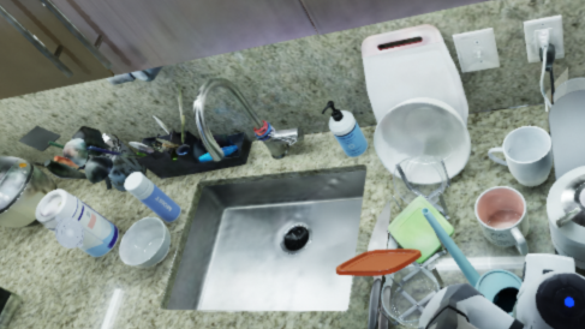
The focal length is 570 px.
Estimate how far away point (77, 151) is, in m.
1.499
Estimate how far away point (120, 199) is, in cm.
174.8
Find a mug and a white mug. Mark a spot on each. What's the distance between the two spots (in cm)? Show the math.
Mug: at (506, 214), depth ~ 122.6 cm
White mug: at (523, 154), depth ~ 126.2 cm
Offset across the image ~ 14.0 cm
Depth offset = 126.2 - 122.6 = 3.6 cm
Distance = sqrt(offset across the image**2 + depth offset**2) = sqrt(14.0**2 + 3.6**2) = 14.5 cm
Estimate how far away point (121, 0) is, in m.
0.857
